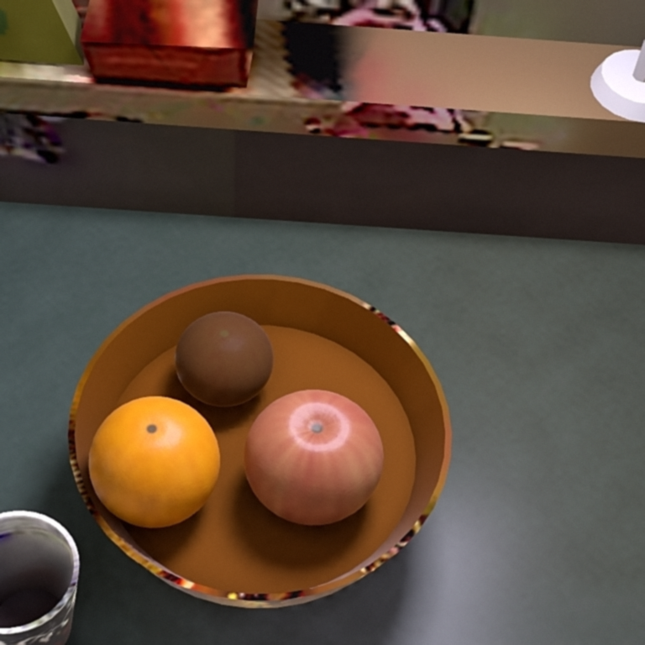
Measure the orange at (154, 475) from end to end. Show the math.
Physical size ≈ 7.6 cm
Endpoints: (154, 396), (154, 527)
Size in the image = 527 - 396 = 131 px
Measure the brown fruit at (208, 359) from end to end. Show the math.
Physical size ≈ 6.3 cm
Endpoints: (174, 359), (273, 359)
Size in the image = 273 - 174 = 99 px
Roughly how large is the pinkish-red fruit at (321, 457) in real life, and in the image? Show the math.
Physical size ≈ 8.3 cm
Endpoints: (243, 457), (383, 457)
Size in the image = 383 - 243 = 140 px
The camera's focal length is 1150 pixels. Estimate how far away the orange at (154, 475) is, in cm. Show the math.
Depth = focal length · physical size / size in the image = 1150 · 7.6 / 131 = 66.7 cm
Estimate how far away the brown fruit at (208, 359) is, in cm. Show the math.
Depth = focal length · physical size / size in the image = 1150 · 6.3 / 99 = 73.2 cm
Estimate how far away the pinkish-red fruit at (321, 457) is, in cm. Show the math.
Depth = focal length · physical size / size in the image = 1150 · 8.3 / 140 = 68.2 cm
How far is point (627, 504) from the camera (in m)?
0.811
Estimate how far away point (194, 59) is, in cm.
80.7
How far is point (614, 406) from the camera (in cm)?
86.1
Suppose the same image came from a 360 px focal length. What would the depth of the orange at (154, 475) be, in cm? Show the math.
Depth = focal length · physical size / size in the image = 360 · 7.6 / 131 = 20.9 cm
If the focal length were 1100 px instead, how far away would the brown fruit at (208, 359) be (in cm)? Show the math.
Depth = focal length · physical size / size in the image = 1100 · 6.3 / 99 = 70.0 cm
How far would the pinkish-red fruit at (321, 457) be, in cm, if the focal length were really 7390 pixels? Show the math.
Depth = focal length · physical size / size in the image = 7390 · 8.3 / 140 = 438.1 cm
